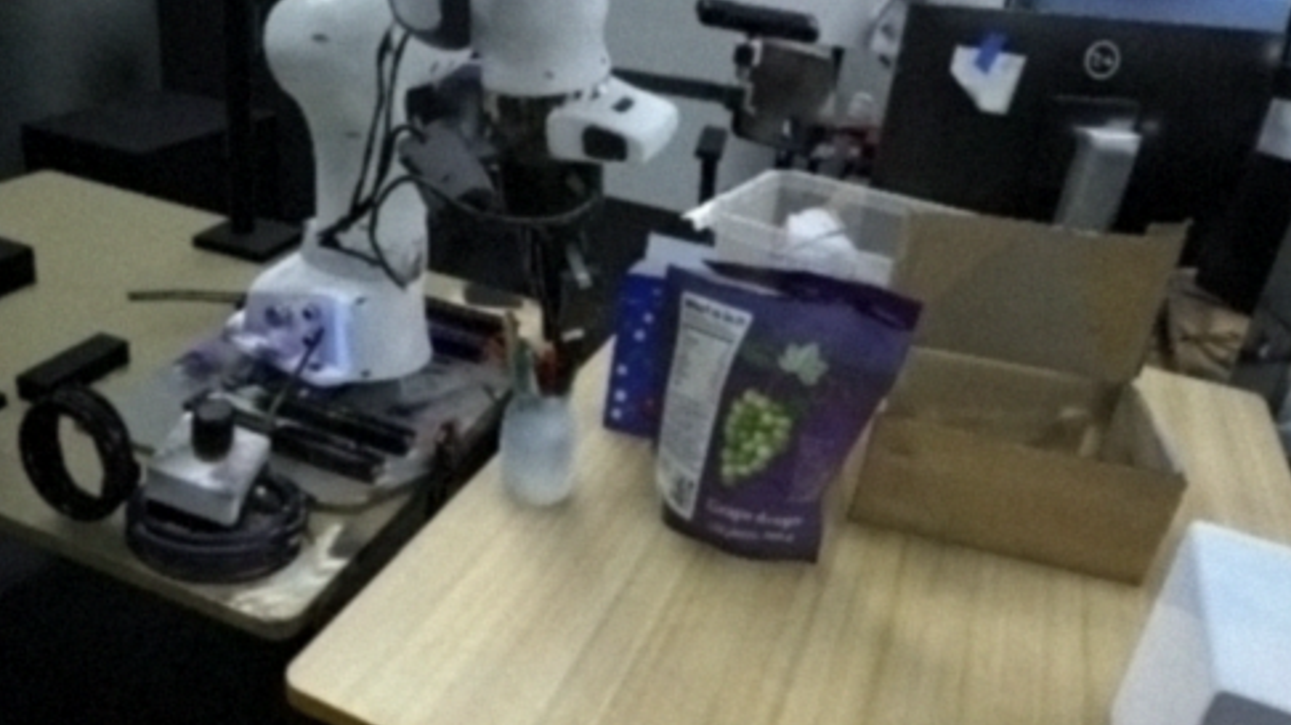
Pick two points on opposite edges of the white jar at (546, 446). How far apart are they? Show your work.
Real size ≈ 6.3 cm
Edge pixels: (500, 446), (575, 446)
Size in the image = 575 − 500 = 75 px
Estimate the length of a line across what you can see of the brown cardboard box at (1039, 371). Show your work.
Real size ≈ 28.8 cm
Edge pixels: (998, 554), (1073, 228)
Size in the image = √((1073 − 998)² + (554 − 228)²) = 335 px
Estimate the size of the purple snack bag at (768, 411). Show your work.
Real size ≈ 23.2 cm
Edge pixels: (738, 557), (798, 271)
Size in the image = √((798 − 738)² + (557 − 271)²) = 292 px
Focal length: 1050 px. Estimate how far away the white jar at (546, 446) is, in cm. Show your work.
Depth = focal length × real size / size in the image = 1050 × 6.3 / 75 = 88.2 cm
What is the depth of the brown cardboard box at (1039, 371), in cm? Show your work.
Depth = focal length × real size / size in the image = 1050 × 28.8 / 335 = 90.3 cm
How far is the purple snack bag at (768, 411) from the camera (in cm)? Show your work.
Depth = focal length × real size / size in the image = 1050 × 23.2 / 292 = 83.4 cm
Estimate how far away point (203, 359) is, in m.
1.151
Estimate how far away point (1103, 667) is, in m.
0.754
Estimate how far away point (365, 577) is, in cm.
206.6
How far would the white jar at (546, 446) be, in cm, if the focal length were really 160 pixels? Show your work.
Depth = focal length × real size / size in the image = 160 × 6.3 / 75 = 13.4 cm
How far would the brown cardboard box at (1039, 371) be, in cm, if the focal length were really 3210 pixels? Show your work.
Depth = focal length × real size / size in the image = 3210 × 28.8 / 335 = 276.0 cm
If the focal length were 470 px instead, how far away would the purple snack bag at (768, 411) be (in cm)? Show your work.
Depth = focal length × real size / size in the image = 470 × 23.2 / 292 = 37.3 cm
